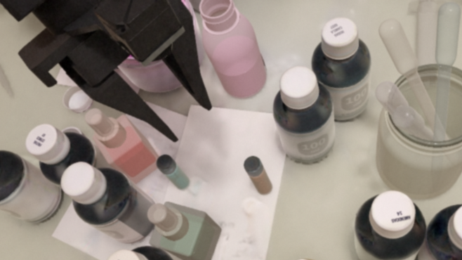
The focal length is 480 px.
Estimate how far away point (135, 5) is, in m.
0.198
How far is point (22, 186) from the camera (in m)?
0.414
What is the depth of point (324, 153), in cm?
42.3
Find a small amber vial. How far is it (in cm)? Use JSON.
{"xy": [262, 187], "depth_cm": 41.2}
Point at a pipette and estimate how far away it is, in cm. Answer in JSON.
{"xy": [406, 114], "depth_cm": 27.5}
